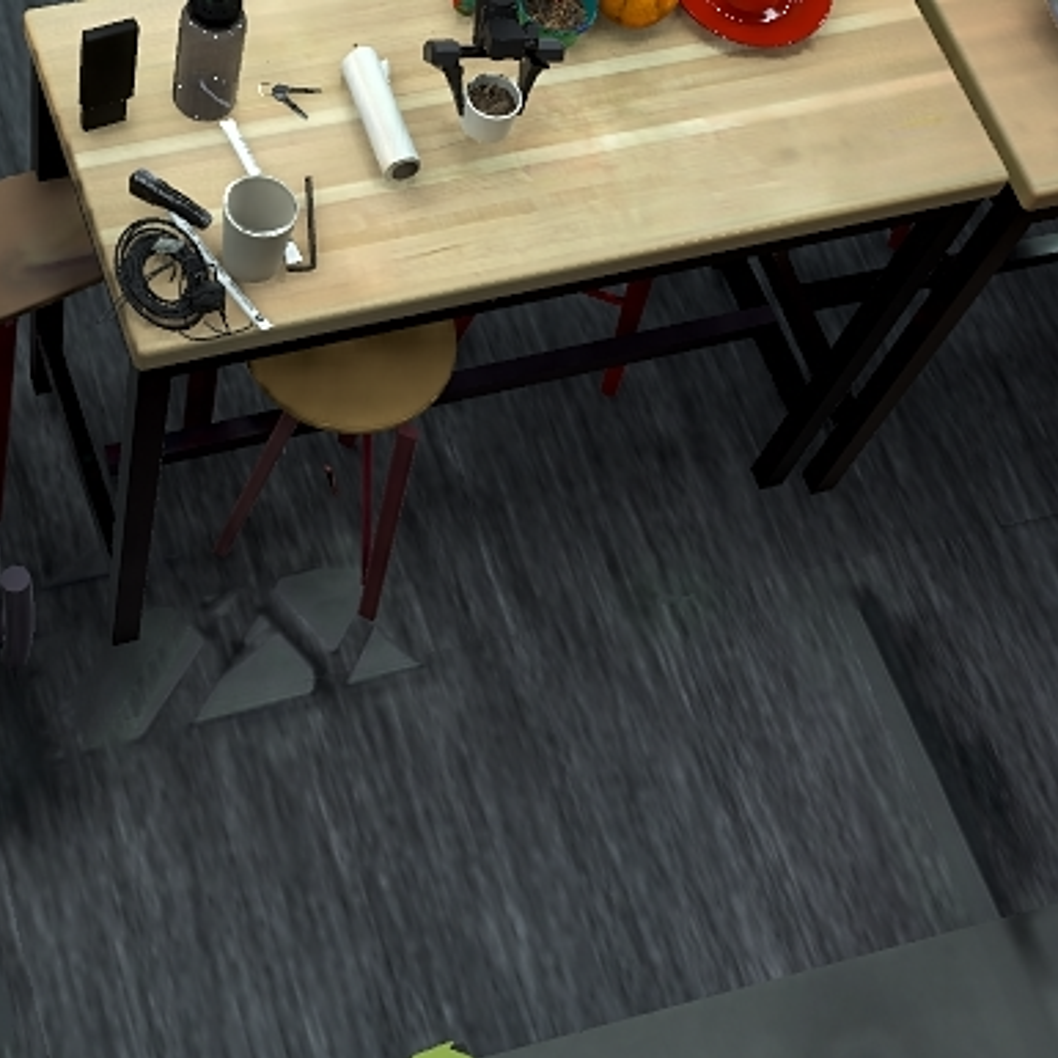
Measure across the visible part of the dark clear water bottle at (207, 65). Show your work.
Real size ≈ 9.0 cm
Endpoints: (176, 61), (241, 70)
Size in pixels = √((241 - 176)² + (70 - 61)²) = 66 px
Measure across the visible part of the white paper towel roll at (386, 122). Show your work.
Real size ≈ 20.2 cm
Endpoints: (357, 48), (408, 178)
Size in pixels = √((408 - 357)² + (178 - 48)²) = 140 px
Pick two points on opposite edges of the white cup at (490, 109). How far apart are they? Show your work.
Real size ≈ 9.8 cm
Endpoints: (484, 142), (498, 74)
Size in pixels = √((498 - 484)² + (142 - 74)²) = 69 px
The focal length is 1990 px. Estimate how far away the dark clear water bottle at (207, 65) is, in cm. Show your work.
Distance = focal length · real size / size in pixels = 1990 · 9.0 / 66 = 271.4 cm
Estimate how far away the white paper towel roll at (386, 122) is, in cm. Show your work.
Distance = focal length · real size / size in pixels = 1990 · 20.2 / 140 = 287.1 cm
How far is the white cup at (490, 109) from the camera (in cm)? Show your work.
Distance = focal length · real size / size in pixels = 1990 · 9.8 / 69 = 282.6 cm
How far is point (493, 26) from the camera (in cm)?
266.4
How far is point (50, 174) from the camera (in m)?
3.113
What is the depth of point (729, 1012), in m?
3.381
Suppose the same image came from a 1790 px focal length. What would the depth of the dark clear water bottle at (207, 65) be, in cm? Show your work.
Distance = focal length · real size / size in pixels = 1790 · 9.0 / 66 = 244.1 cm
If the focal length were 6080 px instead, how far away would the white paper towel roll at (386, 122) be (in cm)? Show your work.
Distance = focal length · real size / size in pixels = 6080 · 20.2 / 140 = 877.3 cm
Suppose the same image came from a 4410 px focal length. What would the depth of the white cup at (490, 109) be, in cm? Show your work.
Distance = focal length · real size / size in pixels = 4410 · 9.8 / 69 = 626.3 cm
